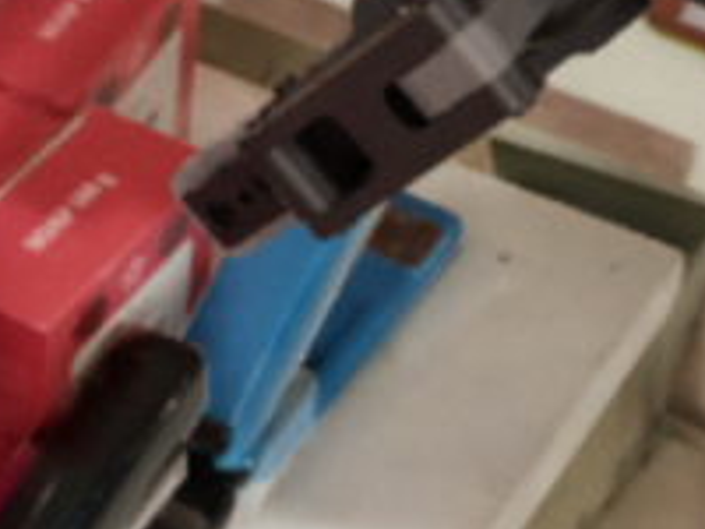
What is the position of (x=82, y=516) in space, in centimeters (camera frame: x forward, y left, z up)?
(62.2, 5.7, -5.3)

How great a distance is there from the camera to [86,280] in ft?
2.089

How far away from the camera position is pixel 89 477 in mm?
627

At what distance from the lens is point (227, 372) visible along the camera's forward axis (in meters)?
0.674

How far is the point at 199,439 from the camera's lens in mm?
671

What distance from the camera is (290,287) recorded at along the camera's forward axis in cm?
68.2

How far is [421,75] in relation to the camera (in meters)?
0.512

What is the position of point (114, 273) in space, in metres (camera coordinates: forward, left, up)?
(0.643, 0.052, -0.002)

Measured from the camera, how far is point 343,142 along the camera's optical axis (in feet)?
1.799

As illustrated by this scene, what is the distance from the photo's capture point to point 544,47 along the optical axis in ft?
1.803

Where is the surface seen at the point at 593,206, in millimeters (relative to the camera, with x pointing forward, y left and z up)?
(1309, -107, 26)

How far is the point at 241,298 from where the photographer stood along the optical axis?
2.238 feet
